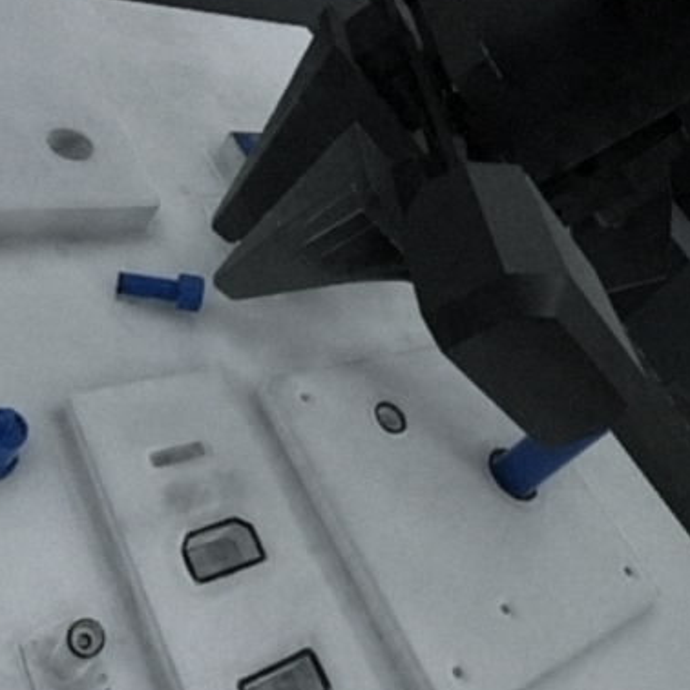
Input: Taking depth into account, what's the distance between the small blue cylinder at (8, 428) and the small blue fastener at (190, 300)?
Output: 0.083 m
Input: Quick one: depth of point (351, 311)?
Output: 0.321 m
Input: Estimate the distance that separates point (508, 530) and point (380, 440).
Output: 0.051 m
